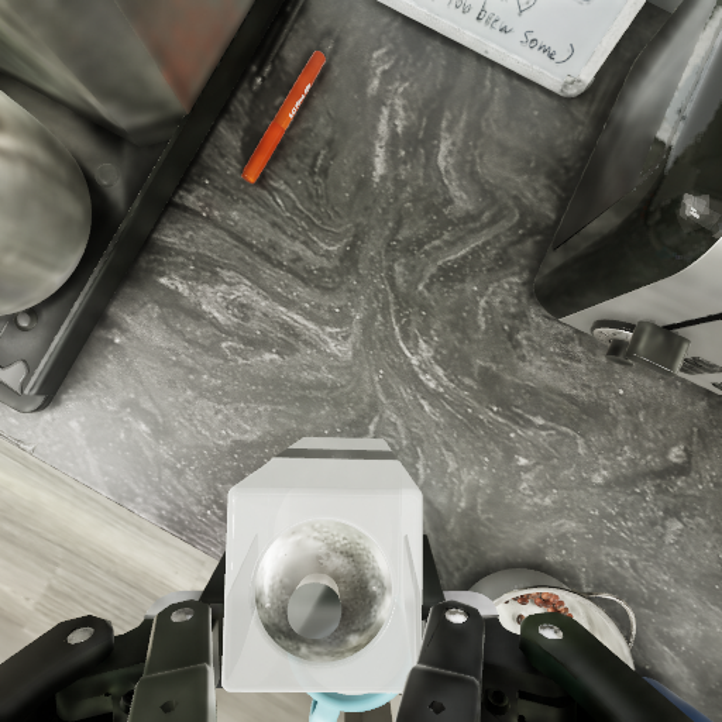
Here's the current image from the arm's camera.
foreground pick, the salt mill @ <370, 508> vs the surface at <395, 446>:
the salt mill @ <370, 508>
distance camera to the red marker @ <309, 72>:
39cm
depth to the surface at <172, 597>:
12cm
